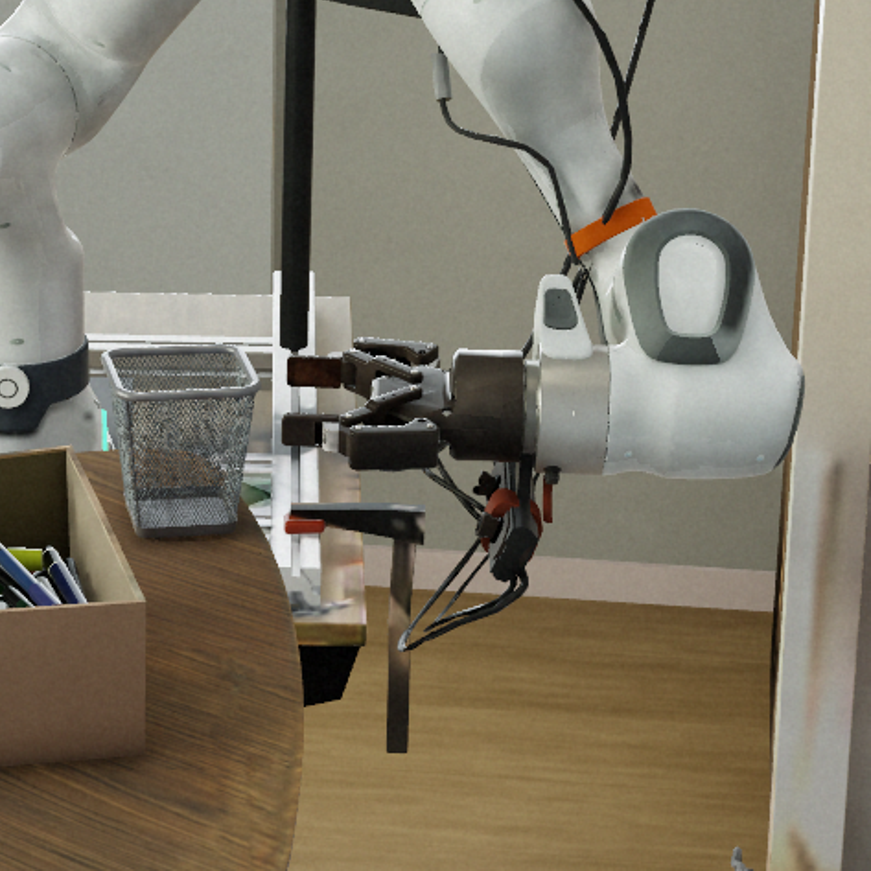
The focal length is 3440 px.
The span of the gray bin seen at 175,522 along its longest direction is 0.4 ft.
The physical width of the gray bin seen at 175,522 comes out to 0.3 ft.
The distance from the camera to the gray bin seen at 175,522 is 7.8 ft.
The pen seen at 69,584 and the gray bin seen at 175,522 are 0.8 ft apart.
